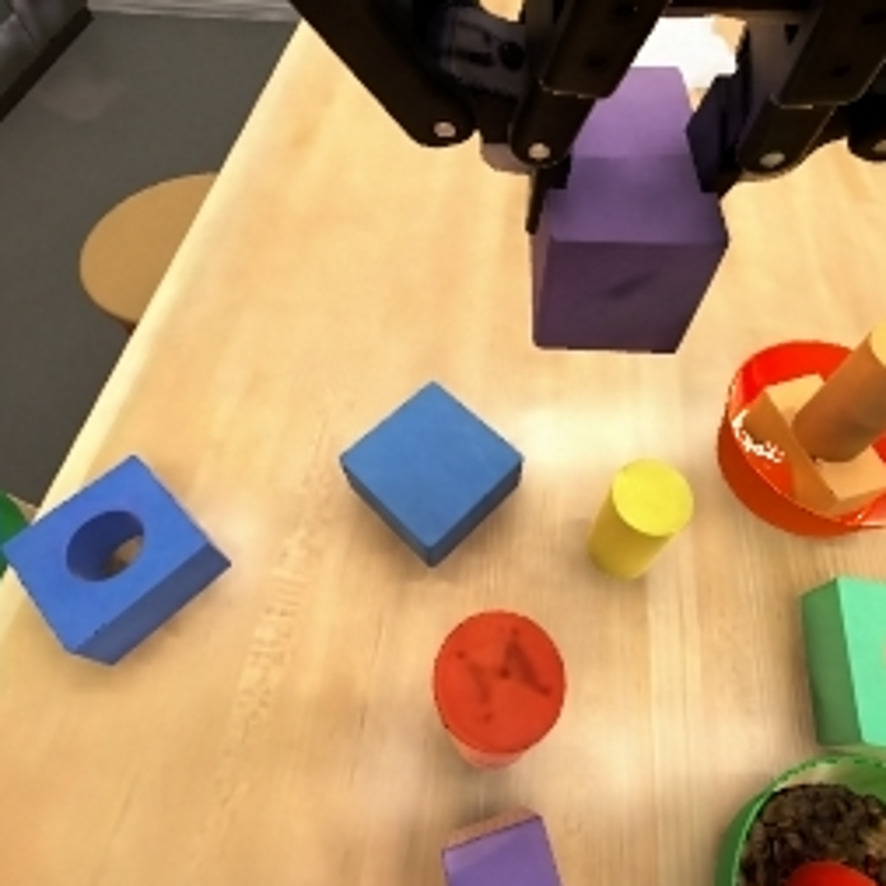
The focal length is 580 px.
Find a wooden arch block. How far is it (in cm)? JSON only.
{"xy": [775, 421], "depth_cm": 34.4}
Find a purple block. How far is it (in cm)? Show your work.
Location: (611, 250)
Opposite edges: (543, 210), (720, 210)
Size in the image = 720 - 543 = 177 px
Physical size ≈ 3.8 cm
Depth = focal length · physical size / size in the image = 580 · 3.8 / 177 = 12.5 cm
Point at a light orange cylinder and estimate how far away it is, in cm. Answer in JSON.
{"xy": [884, 397], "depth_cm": 27.0}
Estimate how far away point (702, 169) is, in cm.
13.0
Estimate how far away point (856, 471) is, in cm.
31.8
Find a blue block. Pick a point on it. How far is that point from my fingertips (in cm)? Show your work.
Where the fingertips would meet: at (606, 203), depth ≈ 15.9 cm
Blue block: at (85, 607), depth ≈ 28.2 cm
Forward = object depth - fingertip depth = 28.2 - 15.9 = 12.3 cm
Right of the fingertips ≈ -22.4 cm
Down from the fingertips ≈ 14.9 cm
Distance = √(forward² + right² + down²) = √(12.3² + (-22.4)² + 14.9²) = 29.6 cm
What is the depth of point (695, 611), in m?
0.32
